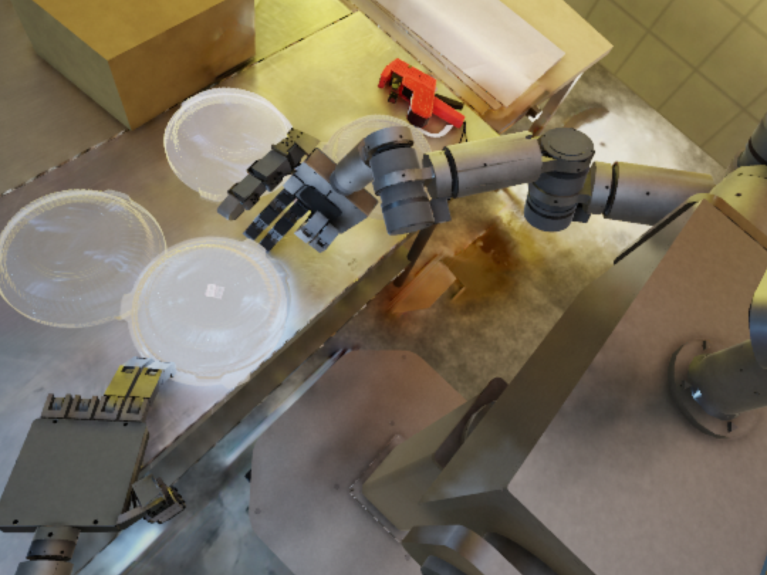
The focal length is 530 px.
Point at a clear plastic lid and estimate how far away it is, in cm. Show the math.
Location: (226, 291)
Edges: (151, 261), (269, 354)
Apparent size = sqrt((269 - 151)^2 + (354 - 261)^2) = 150 px
Real size ≈ 24.1 cm
Depth = focal length * real size / apparent size = 530 * 24.1 / 150 = 85.2 cm
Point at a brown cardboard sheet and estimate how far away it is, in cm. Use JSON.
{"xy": [438, 70], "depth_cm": 134.1}
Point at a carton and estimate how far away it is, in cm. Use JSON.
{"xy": [91, 20], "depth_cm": 88.0}
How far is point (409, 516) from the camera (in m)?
1.036
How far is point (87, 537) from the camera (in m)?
1.223
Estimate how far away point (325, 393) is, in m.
1.319
